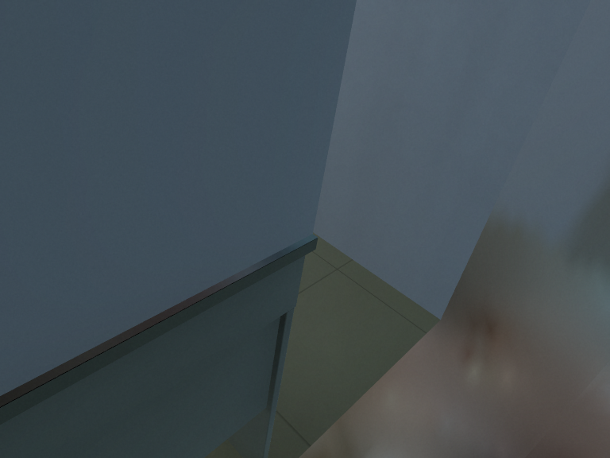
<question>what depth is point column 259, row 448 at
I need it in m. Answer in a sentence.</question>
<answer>From where the picture was taken, point column 259, row 448 is about 1.008 meters away.</answer>
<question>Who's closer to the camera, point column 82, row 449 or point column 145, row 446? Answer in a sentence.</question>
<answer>In the depth comparison of point column 82, row 449 and point column 145, row 446, the closer one is point column 82, row 449.</answer>
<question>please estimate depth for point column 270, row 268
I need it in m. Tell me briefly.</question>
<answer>Point column 270, row 268 sits 0.598 meters from the camera.</answer>
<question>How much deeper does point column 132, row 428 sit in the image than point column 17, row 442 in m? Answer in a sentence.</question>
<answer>Point column 132, row 428 sits deeper in the scene than point column 17, row 442, by 0.158 meters.</answer>
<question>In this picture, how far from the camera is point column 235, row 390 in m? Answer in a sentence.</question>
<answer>The picture puts point column 235, row 390 at a depth of 0.762 meters.</answer>
